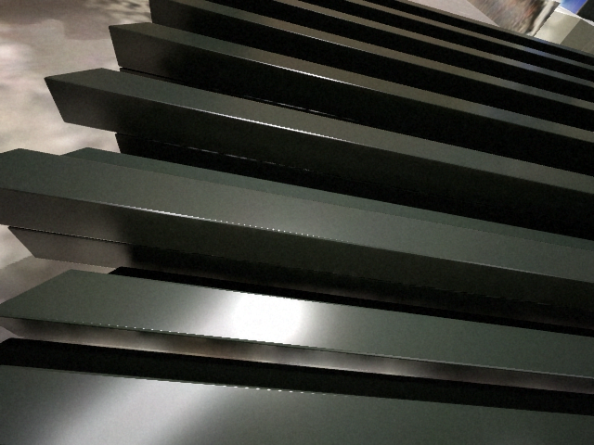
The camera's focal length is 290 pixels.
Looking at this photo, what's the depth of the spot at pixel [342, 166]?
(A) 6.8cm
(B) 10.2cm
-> A
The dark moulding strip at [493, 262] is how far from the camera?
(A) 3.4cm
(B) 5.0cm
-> B
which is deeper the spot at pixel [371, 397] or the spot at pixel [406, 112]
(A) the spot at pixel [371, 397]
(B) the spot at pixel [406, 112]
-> B
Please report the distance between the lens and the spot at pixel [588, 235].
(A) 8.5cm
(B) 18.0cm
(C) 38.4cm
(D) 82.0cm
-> A
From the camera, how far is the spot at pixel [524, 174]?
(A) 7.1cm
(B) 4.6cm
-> A
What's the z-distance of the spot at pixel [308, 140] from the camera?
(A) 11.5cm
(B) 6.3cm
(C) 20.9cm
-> B
